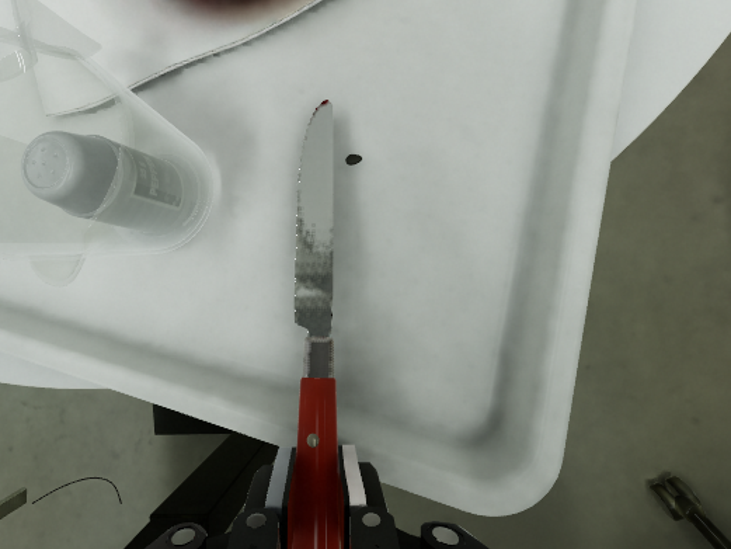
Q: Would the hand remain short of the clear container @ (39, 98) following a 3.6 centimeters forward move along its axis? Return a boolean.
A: false
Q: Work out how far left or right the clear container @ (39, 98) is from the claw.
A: left 12.1 centimeters
